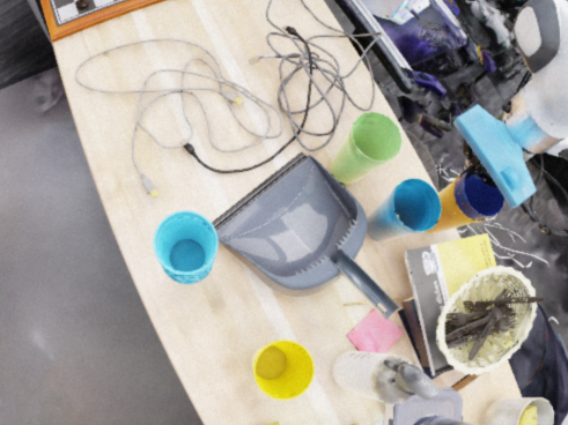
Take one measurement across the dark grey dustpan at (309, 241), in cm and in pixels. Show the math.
Actual size: about 31.8 cm
Edges: (254, 188), (388, 317)
Size in pixels = sqrt((388 - 254)^2 + (317 - 188)^2) = 186 px
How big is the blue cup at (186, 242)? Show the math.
Actual size: about 7.6 cm
Edges: (152, 242), (218, 242)
Size in pixels = 218 - 152 = 66 px
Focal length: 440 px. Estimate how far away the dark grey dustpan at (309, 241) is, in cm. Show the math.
Depth = focal length * actual size / size in pixels = 440 * 31.8 / 186 = 75.2 cm
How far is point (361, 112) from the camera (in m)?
0.867
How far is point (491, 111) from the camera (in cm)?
222.2
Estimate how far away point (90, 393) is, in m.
1.422
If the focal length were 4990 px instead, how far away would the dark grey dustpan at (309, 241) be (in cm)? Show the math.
Depth = focal length * actual size / size in pixels = 4990 * 31.8 / 186 = 853.1 cm
